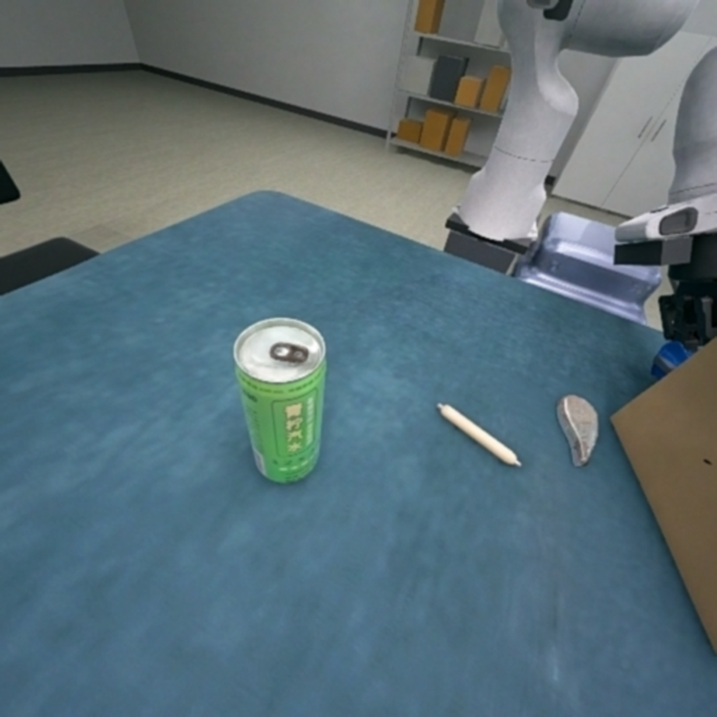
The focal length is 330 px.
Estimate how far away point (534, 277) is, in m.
0.69
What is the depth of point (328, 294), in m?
0.48
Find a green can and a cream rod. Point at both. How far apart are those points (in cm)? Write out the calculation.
Green can: at (265, 367), depth ~ 19.5 cm
Cream rod: at (490, 443), depth ~ 33.1 cm
Difference in the image plane ~ 20.5 cm
Depth difference = 33.1 - 19.5 = 13.6 cm
Total distance = sqrt(difference in the image plane**2 + depth difference**2) = sqrt(20.5**2 + 13.6**2) = 24.6 cm
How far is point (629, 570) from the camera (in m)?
0.28
